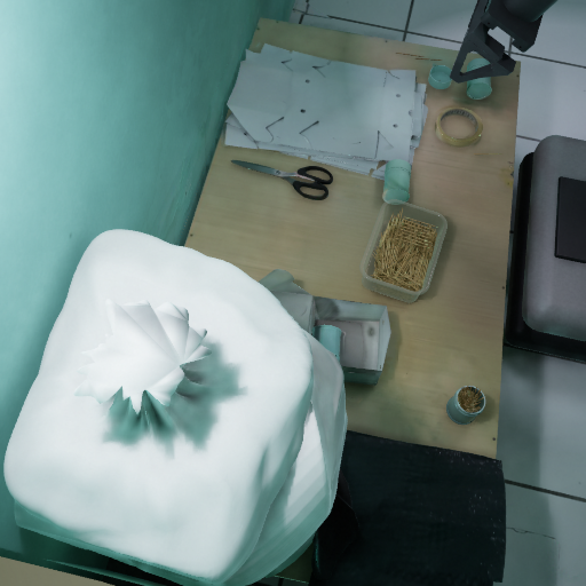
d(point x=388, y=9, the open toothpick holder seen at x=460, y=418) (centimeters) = 130.6
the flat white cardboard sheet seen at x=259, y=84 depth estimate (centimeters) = 132.1
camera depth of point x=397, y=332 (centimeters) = 112.3
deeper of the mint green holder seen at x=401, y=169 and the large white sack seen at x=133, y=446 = mint green holder
